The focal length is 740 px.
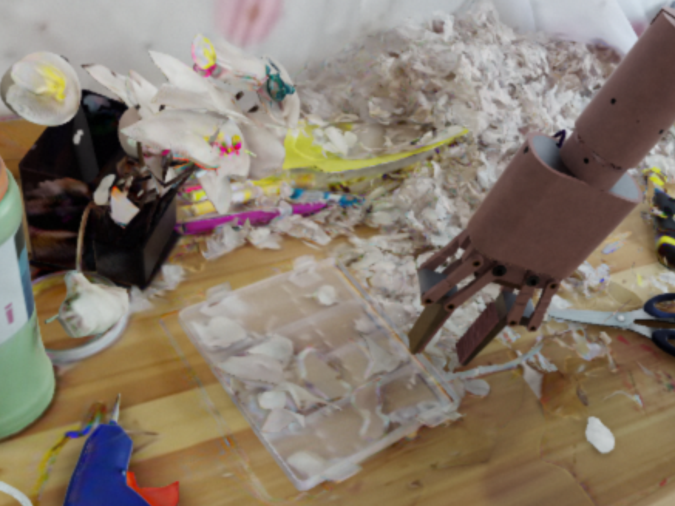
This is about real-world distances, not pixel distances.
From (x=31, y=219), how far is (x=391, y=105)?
361mm

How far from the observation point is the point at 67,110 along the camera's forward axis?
43.4cm

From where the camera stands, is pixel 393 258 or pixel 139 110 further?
pixel 393 258

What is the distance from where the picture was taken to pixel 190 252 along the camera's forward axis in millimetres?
661

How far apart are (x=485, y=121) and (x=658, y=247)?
0.228 meters

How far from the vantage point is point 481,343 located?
0.567m

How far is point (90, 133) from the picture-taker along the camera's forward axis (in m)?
0.650

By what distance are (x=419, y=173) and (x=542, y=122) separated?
16.9 centimetres

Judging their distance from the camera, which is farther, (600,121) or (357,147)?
(357,147)

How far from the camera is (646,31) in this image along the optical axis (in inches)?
15.65

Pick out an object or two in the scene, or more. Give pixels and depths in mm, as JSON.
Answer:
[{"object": "clear plastic box", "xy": [399, 412], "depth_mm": 565}, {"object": "black vase", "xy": [138, 144], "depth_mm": 477}, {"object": "yellow sheet", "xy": [349, 147], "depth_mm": 756}]

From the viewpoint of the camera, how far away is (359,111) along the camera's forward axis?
2.629 ft

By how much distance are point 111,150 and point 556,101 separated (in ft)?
1.609

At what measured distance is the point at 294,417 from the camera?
54.1 centimetres

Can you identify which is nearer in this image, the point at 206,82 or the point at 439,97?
the point at 206,82

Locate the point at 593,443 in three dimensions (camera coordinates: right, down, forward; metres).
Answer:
(0.202, 0.151, 0.570)

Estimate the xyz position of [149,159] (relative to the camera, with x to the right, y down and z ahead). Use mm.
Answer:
(-127, -64, 527)

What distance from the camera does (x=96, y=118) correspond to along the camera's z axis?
2.093 ft
